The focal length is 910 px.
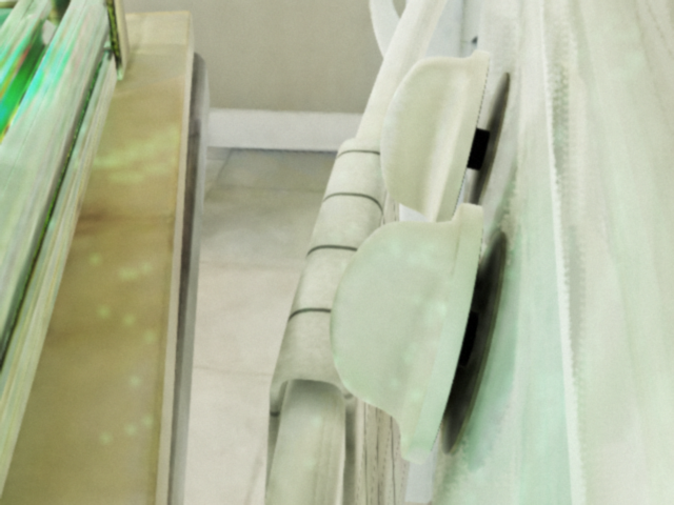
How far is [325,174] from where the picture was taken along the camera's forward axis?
2.063 metres

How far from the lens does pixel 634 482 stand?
2.82 inches

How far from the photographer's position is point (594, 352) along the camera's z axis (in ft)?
0.312

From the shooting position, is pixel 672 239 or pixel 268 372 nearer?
pixel 672 239

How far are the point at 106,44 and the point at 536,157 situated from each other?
30.8 cm

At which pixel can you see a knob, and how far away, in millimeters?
[448, 108], 249 millimeters

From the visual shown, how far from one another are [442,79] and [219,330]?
4.472 feet

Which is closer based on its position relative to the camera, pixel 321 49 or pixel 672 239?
pixel 672 239

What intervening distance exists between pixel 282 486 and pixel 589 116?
0.160 metres

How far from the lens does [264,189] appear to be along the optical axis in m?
2.005

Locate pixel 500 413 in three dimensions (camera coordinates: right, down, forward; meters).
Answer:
(0.025, 0.024, 0.138)

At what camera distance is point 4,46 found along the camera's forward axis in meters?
0.356

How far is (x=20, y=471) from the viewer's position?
0.716ft

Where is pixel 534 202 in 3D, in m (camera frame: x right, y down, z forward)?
(0.034, -0.009, 0.159)

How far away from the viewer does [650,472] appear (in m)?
0.068

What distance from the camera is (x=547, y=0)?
0.703 ft

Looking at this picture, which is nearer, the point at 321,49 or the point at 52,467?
the point at 52,467

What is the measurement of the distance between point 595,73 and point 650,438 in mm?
72
